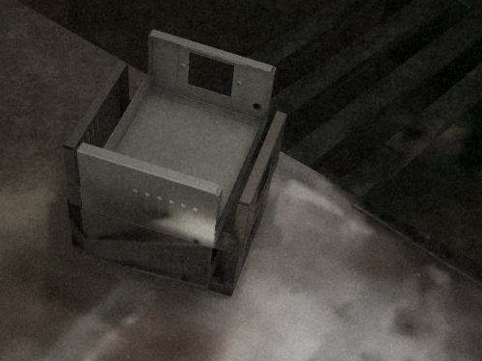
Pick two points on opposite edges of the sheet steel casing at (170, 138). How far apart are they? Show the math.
Actual size ~ 23.0 cm
Edge pixels: (143, 227), (201, 43)
Size in the image = sqrt((201 - 143)**2 + (227 - 43)**2) = 193 px
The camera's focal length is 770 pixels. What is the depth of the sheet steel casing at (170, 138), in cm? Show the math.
Distance = focal length * actual size / size in the image = 770 * 23.0 / 193 = 91.8 cm
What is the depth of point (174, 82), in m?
0.964
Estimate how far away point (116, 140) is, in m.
0.899
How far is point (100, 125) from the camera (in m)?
0.925
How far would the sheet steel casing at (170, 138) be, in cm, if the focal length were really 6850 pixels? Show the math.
Distance = focal length * actual size / size in the image = 6850 * 23.0 / 193 = 816.3 cm
